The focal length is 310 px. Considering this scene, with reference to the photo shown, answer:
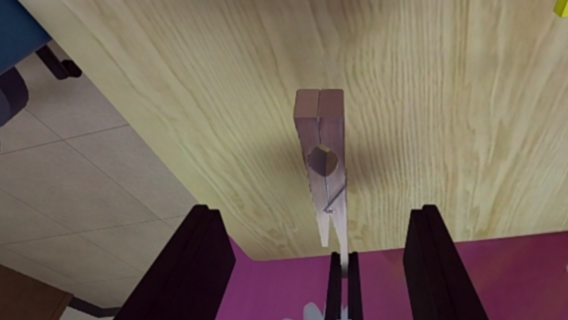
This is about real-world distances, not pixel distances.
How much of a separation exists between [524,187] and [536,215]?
0.247ft

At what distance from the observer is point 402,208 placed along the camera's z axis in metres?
0.38

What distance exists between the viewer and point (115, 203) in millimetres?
1835

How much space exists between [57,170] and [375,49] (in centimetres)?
180.6

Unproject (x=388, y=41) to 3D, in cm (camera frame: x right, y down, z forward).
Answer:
(8.9, -9.5, 24.1)

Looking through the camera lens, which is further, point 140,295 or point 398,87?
point 398,87

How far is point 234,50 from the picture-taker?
10.81 inches

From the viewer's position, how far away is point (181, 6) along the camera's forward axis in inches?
10.19

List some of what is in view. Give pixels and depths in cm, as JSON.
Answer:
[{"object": "wooden clamp", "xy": [325, 125], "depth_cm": 9.9}]

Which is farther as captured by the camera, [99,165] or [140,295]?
[99,165]

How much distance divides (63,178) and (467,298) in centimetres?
197.2

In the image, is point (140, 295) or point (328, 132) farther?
point (328, 132)

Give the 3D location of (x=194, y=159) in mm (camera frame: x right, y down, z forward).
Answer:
(-91, 1, 376)

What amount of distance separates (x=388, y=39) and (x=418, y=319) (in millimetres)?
227

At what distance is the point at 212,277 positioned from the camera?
0.274 feet

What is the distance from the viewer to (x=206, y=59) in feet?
0.94

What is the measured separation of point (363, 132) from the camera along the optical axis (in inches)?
12.12

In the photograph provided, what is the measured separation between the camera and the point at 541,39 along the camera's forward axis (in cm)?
21.3
